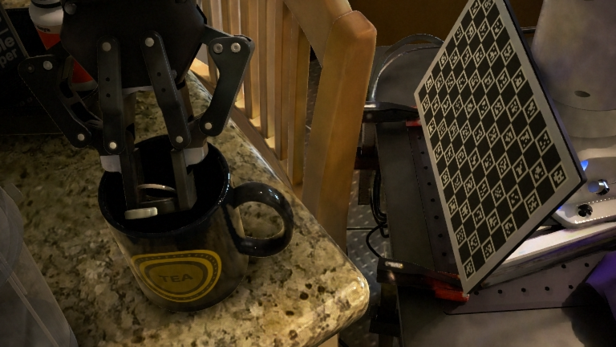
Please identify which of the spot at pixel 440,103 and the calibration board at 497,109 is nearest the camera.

the calibration board at 497,109

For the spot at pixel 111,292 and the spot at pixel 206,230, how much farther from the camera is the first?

76 mm

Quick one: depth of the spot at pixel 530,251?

649 mm

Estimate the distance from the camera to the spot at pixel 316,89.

1985 mm

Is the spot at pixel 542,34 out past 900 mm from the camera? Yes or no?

no

